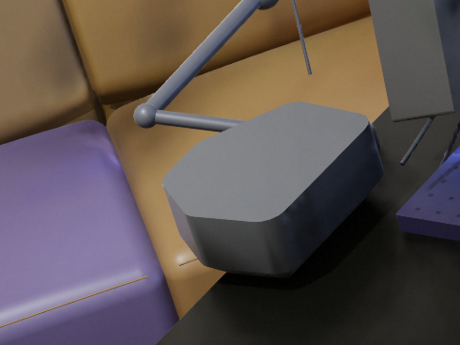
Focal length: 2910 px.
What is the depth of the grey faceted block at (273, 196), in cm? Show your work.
Physical size ≈ 22.3 cm
Edges: (181, 237), (378, 150)
Size in the image = √((378 - 181)² + (237 - 150)²) = 215 px
Distance = focal length × physical size / size in the image = 2910 × 22.3 / 215 = 301.8 cm
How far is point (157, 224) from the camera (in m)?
3.651
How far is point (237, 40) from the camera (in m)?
3.977
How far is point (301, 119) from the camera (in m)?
3.050
